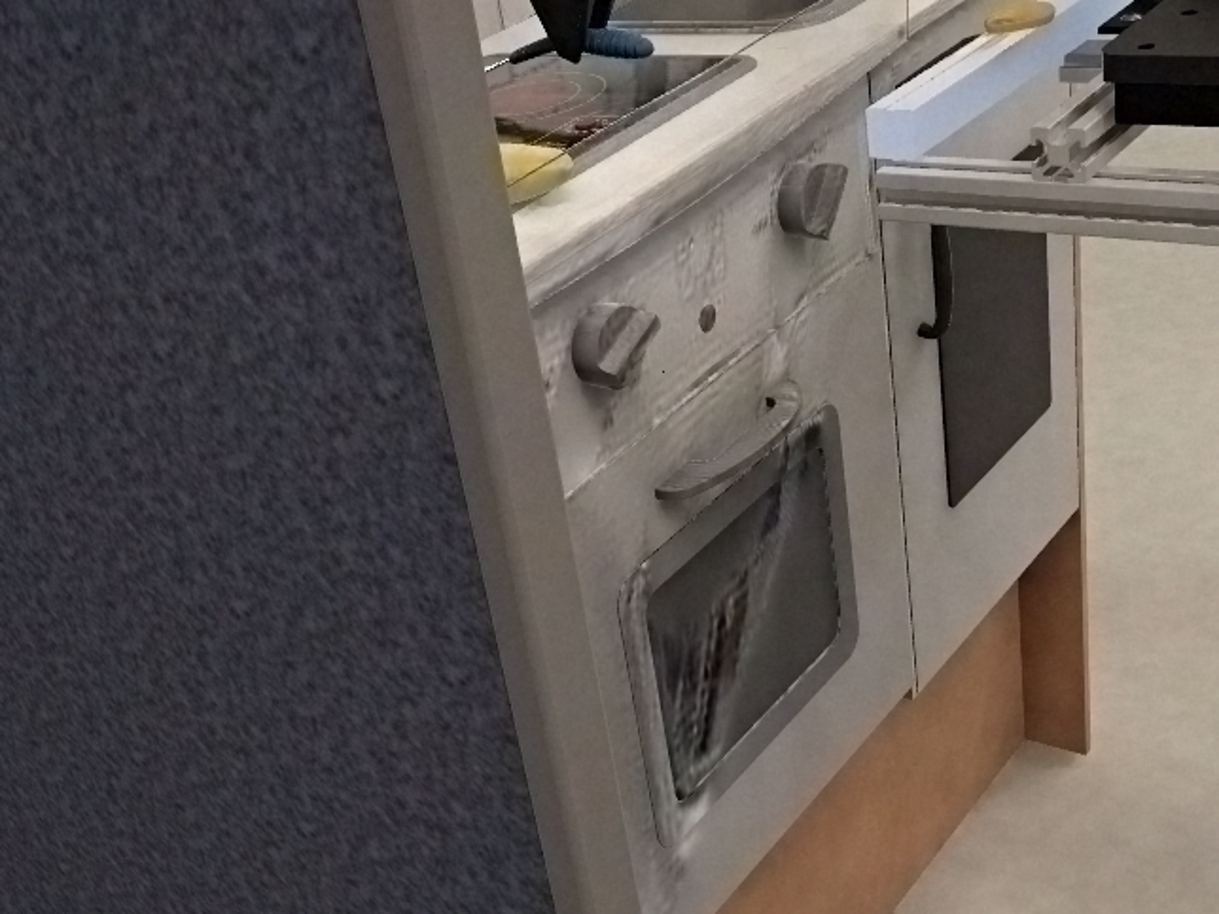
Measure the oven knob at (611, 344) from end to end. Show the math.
Physical span ≈ 3.9 cm
Opposite edges: (598, 385), (625, 305)
Apparent span = √((625 − 598)² + (385 − 305)²) = 84 px
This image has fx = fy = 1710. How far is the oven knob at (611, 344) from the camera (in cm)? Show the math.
Distance = focal length × physical span ÷ apparent span = 1710 × 3.9 ÷ 84 = 79.4 cm
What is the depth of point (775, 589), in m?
0.958
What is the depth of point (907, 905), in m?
1.304
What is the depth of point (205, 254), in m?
0.547
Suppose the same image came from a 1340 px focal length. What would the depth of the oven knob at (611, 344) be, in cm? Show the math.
Distance = focal length × physical span ÷ apparent span = 1340 × 3.9 ÷ 84 = 62.2 cm
